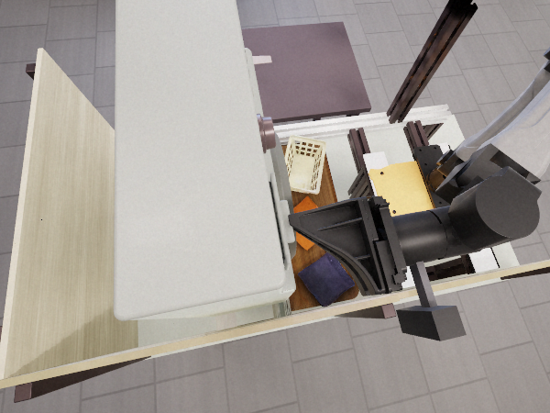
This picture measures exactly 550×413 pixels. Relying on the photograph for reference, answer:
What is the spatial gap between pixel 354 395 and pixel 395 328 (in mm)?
362

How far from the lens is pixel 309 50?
1.14 m

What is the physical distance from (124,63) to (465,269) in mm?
776

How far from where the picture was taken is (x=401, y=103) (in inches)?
29.77

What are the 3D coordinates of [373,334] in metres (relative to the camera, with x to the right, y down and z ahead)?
(0.490, 0.626, 1.501)

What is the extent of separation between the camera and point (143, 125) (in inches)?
12.68

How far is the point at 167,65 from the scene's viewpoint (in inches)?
13.67

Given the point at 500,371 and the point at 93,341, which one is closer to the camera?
the point at 93,341

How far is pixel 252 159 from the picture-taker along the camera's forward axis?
0.31m

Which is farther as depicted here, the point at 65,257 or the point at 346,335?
the point at 346,335

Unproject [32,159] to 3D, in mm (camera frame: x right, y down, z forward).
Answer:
(-391, -78, 534)

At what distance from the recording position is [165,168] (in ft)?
1.00

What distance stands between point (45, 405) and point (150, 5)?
171.7cm

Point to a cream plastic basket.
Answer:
[302,177]

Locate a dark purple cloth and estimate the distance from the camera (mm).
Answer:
(326, 281), 728 mm

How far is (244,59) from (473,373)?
176.8 centimetres

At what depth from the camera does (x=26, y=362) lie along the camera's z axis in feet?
1.53

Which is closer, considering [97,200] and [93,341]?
[93,341]

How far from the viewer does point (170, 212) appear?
29.2 cm

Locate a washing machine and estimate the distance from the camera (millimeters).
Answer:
(196, 264), 277 millimeters
